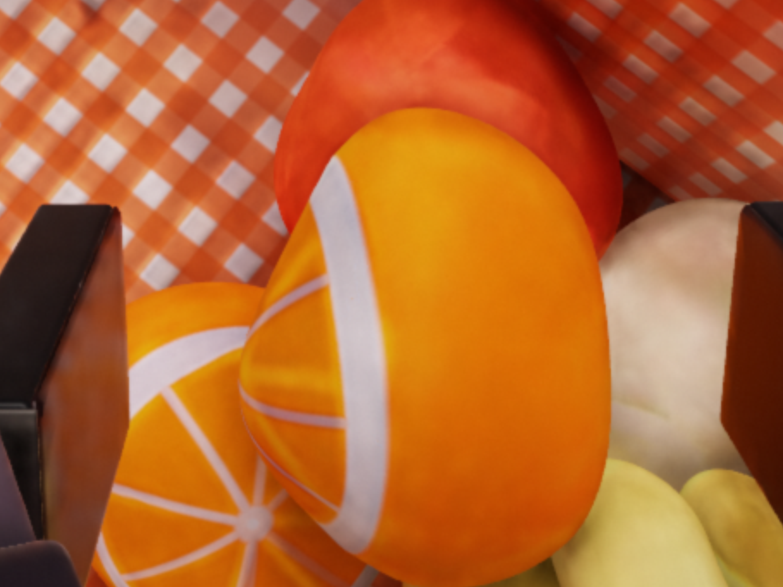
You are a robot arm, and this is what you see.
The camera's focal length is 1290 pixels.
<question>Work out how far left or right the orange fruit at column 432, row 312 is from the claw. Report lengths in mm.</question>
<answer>right 3</answer>
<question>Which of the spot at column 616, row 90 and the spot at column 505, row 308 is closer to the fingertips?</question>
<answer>spot at column 505, row 308</answer>
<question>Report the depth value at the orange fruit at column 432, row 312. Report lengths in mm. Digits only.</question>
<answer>140</answer>
